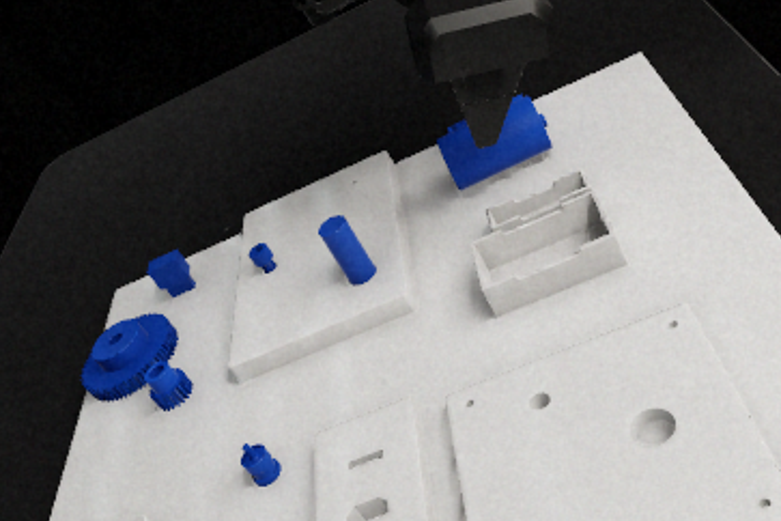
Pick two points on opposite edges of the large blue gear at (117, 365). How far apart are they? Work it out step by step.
Real size: about 6.1 cm
Edge pixels: (90, 393), (165, 318)
Apparent size = sqrt((165 - 90)^2 + (393 - 318)^2) = 106 px
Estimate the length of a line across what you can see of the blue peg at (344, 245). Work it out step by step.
Real size: about 3.9 cm
Edge pixels: (328, 219), (366, 281)
Apparent size = sqrt((366 - 328)^2 + (281 - 219)^2) = 73 px
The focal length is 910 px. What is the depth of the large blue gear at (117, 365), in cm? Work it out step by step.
Distance = focal length * real size / apparent size = 910 * 6.1 / 106 = 52.4 cm
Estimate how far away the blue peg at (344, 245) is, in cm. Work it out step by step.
Distance = focal length * real size / apparent size = 910 * 3.9 / 73 = 48.6 cm
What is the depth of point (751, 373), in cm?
34.8
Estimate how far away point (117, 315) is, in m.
0.611
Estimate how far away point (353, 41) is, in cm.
80.3
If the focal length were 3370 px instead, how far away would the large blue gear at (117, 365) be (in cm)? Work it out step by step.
Distance = focal length * real size / apparent size = 3370 * 6.1 / 106 = 193.9 cm
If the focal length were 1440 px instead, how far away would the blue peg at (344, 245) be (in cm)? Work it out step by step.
Distance = focal length * real size / apparent size = 1440 * 3.9 / 73 = 76.9 cm
